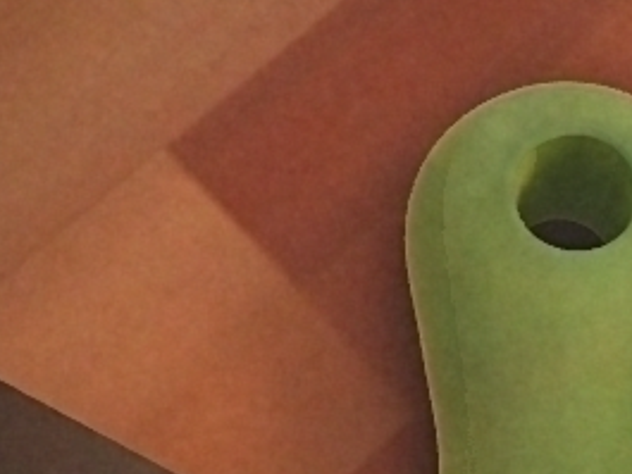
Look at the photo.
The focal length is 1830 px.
Query: Estimate depth: point (x=134, y=122). Roughly is fine.
Result: 15cm
Query: Depth estimate for point (x=358, y=317), please. Roughly is fine.
Result: 14cm
Query: Distance, point (x=129, y=127) to point (x=389, y=472)? Roughly is fine.
Result: 4cm
Query: What's the camera's distance to point (x=397, y=98)? Roughly is fine.
Result: 15cm
Query: How far away does point (x=27, y=153) sit from the point where this was shot? Roughly is fine.
Result: 15cm
Query: How far is point (x=129, y=127) from where the picture was taken? Roughly is fine.
Result: 15cm
